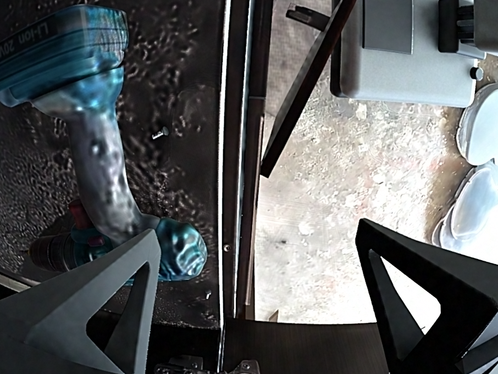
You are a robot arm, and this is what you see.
**Question:** The cordless drill at (85, 86) — how much sideways and how much up or down to line up? Tell me briefly.
**Answer:** About 96 millimeters left and 61 millimeters up.

**Question:** how far r the fingers from the leaning door panel at (322, 22)
Tell me briefly.
**Answer:** Close to 386 millimeters.

**Question:** Distance the end effector must still advance to come level with the cordless drill at (85, 86)? Tell me briefly.
**Answer:** Around 50 millimeters forward.

